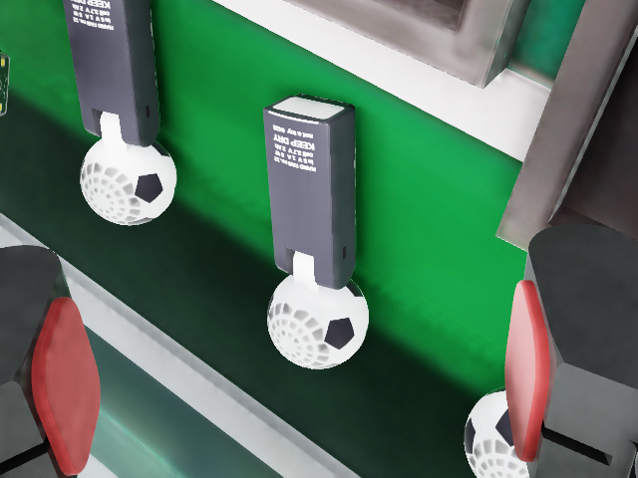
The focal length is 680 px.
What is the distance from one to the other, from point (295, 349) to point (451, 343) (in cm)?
9.8

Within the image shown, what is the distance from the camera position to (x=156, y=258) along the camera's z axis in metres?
0.58

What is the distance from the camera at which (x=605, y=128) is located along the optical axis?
0.28m

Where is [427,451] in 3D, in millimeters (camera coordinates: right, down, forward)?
(81, 159, 506)

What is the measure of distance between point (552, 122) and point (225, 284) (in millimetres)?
330

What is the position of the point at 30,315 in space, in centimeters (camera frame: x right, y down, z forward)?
(-5.9, 1.5, 13.7)

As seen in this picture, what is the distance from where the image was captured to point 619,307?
13.1cm

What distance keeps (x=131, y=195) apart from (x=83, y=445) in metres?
0.32

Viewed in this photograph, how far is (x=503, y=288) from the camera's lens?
0.38 m

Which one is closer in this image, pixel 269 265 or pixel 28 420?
pixel 28 420

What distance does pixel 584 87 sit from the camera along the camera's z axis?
254 millimetres

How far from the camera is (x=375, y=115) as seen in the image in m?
0.36

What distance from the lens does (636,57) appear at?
25.6 centimetres

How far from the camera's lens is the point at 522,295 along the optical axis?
0.14 m

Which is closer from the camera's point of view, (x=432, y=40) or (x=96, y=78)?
(x=432, y=40)

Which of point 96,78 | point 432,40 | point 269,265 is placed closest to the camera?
point 432,40

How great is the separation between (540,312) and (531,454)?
1.15 inches

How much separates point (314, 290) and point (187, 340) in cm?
25.9

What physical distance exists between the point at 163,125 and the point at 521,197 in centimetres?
27.4

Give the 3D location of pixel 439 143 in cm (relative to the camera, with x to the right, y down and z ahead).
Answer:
(6.2, -4.9, 34.9)

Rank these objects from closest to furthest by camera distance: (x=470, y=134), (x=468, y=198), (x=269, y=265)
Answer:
(x=470, y=134), (x=468, y=198), (x=269, y=265)

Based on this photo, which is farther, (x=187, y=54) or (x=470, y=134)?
(x=187, y=54)

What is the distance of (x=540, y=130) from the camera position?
0.27m
